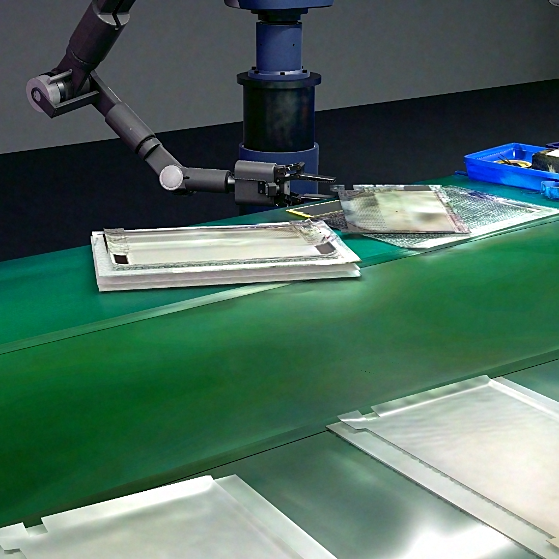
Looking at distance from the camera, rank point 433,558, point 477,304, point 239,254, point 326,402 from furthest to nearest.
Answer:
point 239,254 → point 477,304 → point 326,402 → point 433,558

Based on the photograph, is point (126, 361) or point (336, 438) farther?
point (126, 361)

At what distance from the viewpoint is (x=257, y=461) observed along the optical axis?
129.0 cm

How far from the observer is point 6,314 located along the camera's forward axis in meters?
1.733

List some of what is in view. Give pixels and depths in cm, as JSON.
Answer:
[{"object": "green conveyor belt", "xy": [153, 412], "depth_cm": 140.8}, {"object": "whitish rectangular panel", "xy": [425, 205], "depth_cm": 231.8}, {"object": "flat black rectangular sheet", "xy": [302, 210], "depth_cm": 229.0}]

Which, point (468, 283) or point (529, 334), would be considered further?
point (468, 283)

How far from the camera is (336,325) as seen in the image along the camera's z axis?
1.695 metres

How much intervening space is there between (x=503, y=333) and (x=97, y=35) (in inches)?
45.56

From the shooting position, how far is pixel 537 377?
1.518m

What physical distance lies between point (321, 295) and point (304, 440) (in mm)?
505

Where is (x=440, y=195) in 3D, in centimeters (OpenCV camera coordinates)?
(31.8, -16.6, 239.6)

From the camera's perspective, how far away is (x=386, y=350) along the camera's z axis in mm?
1605

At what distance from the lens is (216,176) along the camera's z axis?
2.481m

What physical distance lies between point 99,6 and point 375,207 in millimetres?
676

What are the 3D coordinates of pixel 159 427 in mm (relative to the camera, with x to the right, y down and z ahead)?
(-136, 167, 1371)

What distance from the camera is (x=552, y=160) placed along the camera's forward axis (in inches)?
97.09

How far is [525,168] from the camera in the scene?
2.449 m

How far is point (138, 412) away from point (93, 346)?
0.745ft
